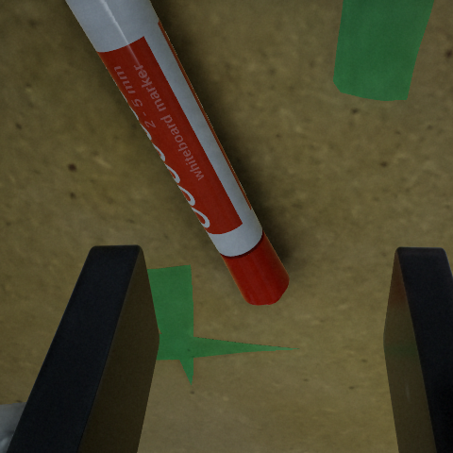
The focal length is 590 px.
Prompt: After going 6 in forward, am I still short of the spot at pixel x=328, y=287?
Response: nope

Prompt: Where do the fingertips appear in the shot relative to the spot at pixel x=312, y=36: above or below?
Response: below

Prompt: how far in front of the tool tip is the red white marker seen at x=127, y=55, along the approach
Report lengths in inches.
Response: 2.8 in

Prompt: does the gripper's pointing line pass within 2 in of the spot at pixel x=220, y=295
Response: nope

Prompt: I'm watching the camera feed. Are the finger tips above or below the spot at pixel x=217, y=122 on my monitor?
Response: below

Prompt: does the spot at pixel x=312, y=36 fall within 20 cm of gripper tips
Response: yep

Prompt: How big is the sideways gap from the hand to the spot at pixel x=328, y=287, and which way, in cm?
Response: right by 1.7 cm

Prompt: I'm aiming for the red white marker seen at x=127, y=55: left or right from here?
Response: left

